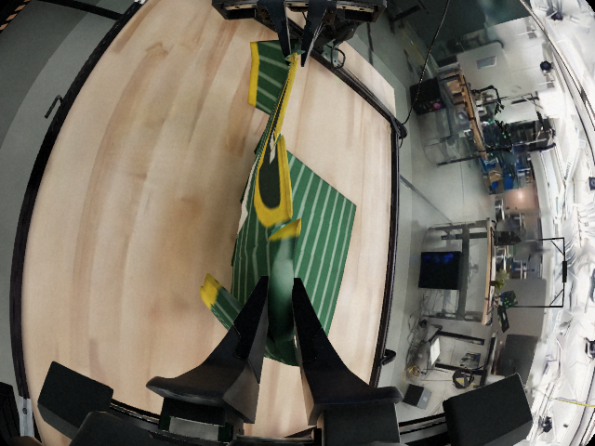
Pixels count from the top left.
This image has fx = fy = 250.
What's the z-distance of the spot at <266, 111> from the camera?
I'd say 367 mm.
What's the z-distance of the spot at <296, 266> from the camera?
I'd say 427 mm.
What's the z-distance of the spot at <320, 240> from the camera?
I'd say 469 mm.
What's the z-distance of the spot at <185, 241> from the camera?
I'd say 314 mm.
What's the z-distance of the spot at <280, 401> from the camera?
I'd say 384 mm.
